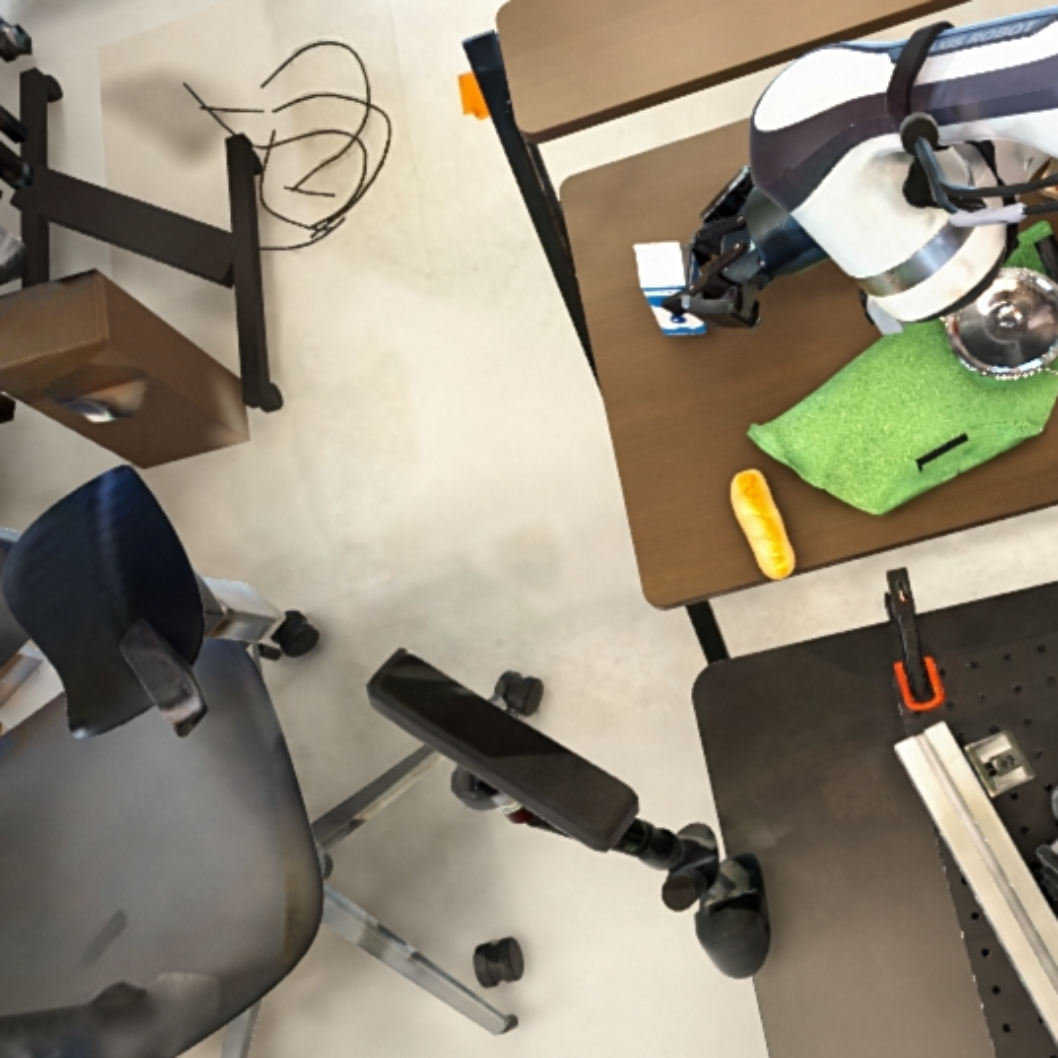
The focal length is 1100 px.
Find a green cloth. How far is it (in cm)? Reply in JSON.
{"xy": [913, 430], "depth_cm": 92.5}
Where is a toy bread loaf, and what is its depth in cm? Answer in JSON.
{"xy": [759, 525], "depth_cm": 91.3}
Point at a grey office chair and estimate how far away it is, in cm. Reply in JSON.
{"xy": [52, 879], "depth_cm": 117.4}
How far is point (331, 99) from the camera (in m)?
2.072
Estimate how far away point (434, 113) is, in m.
2.014
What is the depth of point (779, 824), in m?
0.845
